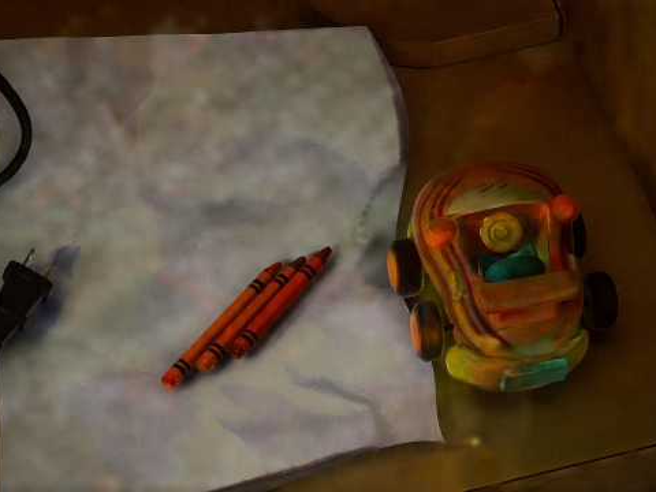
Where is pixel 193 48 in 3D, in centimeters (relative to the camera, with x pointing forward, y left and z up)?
(119.8, 7.1, 10.4)

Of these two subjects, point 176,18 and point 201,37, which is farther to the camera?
point 176,18

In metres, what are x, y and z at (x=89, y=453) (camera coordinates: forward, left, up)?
(1.079, 0.113, -0.098)

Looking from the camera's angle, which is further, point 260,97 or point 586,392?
point 260,97

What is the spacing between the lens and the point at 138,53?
3.898ft

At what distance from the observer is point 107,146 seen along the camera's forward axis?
3.884 feet

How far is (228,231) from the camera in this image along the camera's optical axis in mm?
1169

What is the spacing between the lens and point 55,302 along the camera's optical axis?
3.763ft

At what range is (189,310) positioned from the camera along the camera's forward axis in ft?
3.726

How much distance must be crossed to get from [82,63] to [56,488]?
0.782ft

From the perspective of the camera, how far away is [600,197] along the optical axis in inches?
46.03

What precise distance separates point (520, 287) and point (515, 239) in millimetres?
44

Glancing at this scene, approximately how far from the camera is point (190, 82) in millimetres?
1197

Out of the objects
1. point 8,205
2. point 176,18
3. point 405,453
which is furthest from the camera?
point 176,18

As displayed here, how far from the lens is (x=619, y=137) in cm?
118.8

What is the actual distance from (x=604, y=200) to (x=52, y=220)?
28.3cm

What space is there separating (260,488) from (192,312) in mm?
117
